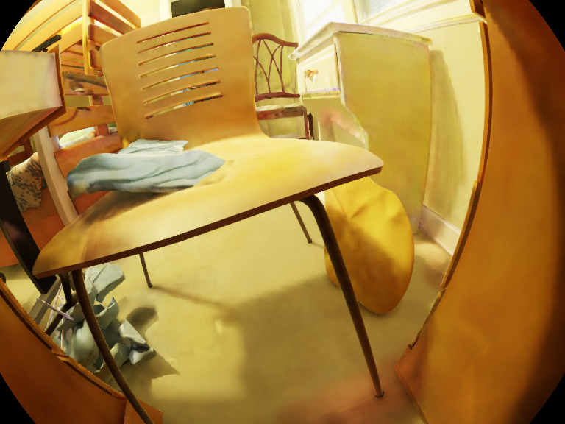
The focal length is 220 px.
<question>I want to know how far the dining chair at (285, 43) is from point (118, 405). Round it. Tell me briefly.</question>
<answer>Roughly 163 cm.</answer>
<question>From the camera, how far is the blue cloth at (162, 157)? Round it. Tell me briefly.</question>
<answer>It's 28 cm away.</answer>
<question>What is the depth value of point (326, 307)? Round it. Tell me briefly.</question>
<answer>Roughly 56 cm.</answer>
